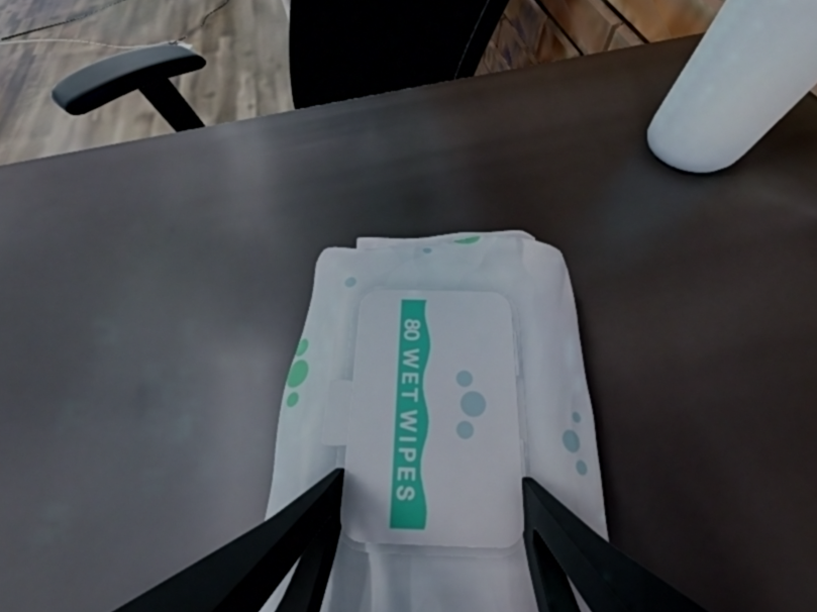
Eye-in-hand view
required lateral move for the white vase at x=774, y=47 - right
the white vase at x=774, y=47 offset from the fingertips along pointing direction - 11.2 cm
